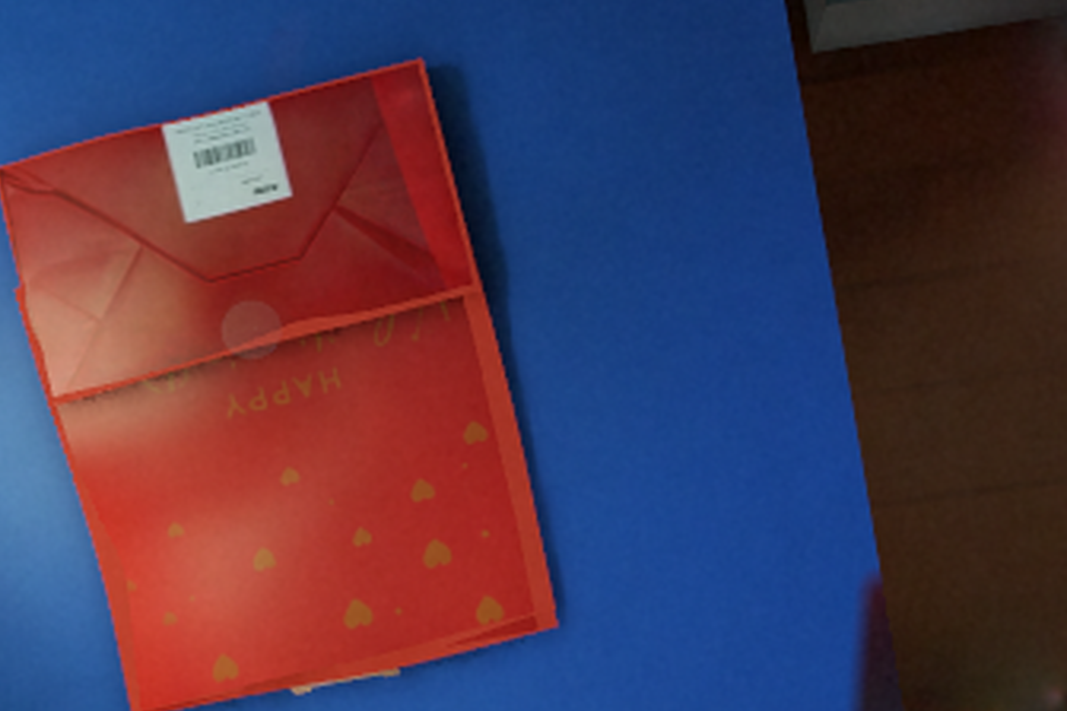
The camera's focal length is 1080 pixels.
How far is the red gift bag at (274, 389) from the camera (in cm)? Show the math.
Actual size: about 23.5 cm
Edges: (202, 114), (350, 678)
Size in the image = sqrt((350 - 202)^2 + (678 - 114)^2) = 583 px
Distance from the camera = focal length * actual size / size in the image = 1080 * 23.5 / 583 = 43.5 cm
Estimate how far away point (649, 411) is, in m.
0.44
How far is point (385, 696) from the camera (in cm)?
44.2
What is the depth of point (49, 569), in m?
0.45
